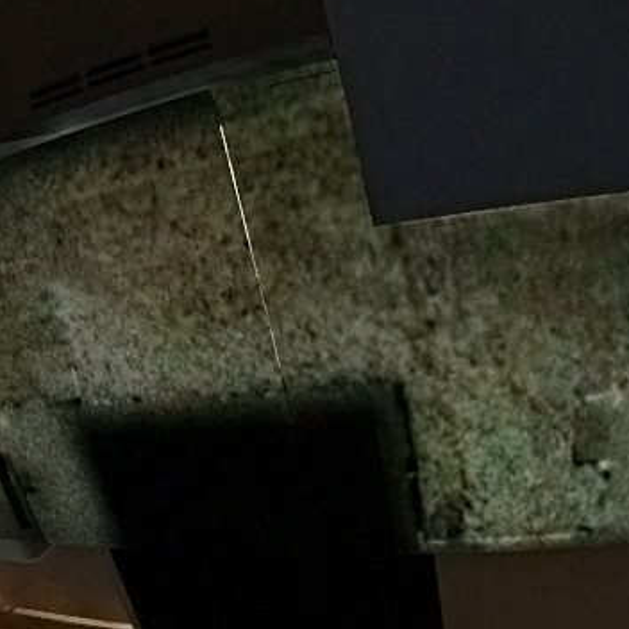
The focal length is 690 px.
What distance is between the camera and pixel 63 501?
1.48 meters

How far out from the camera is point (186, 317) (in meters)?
1.23

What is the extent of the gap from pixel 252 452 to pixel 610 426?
653mm

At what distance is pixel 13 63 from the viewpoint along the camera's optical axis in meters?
1.16

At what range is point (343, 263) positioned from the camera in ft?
3.66

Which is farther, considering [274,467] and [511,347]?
[274,467]

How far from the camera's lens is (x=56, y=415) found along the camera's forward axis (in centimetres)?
139.6

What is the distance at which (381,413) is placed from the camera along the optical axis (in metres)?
1.18

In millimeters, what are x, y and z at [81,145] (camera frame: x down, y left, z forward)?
(-310, 417, 1172)

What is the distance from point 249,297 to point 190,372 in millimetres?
199

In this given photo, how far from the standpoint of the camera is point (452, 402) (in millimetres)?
1140

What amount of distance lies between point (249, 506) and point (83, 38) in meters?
0.94

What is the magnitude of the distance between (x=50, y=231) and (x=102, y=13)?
1.396 feet

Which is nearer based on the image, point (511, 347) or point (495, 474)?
point (511, 347)

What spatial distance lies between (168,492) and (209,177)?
2.164 ft

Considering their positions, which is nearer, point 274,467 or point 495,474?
point 495,474

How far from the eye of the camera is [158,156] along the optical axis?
1139 millimetres

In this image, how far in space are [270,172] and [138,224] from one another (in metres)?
0.27

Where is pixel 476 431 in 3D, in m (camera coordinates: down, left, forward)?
(0.197, -0.277, 1.144)

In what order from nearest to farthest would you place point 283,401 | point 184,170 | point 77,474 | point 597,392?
point 597,392
point 184,170
point 283,401
point 77,474

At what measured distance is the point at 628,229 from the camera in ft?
3.19

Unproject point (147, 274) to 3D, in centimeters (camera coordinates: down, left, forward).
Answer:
(-7.4, 30.1, 122.0)

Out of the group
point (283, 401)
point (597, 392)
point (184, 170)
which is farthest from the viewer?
point (283, 401)
